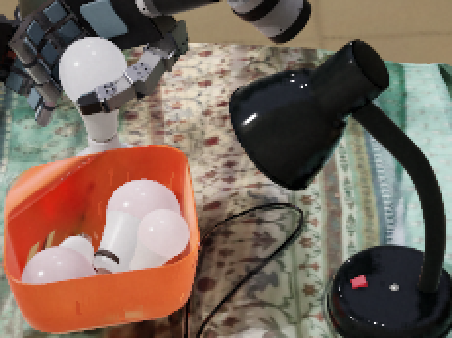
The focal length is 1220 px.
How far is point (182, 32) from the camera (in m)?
1.555
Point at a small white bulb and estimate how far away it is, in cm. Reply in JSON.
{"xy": [167, 229], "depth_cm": 141.1}
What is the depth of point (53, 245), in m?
1.463
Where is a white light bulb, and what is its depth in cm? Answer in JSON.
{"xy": [75, 65], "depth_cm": 152.0}
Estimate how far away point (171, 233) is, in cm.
141.1
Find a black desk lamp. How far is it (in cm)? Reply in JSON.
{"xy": [310, 112], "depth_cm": 127.1}
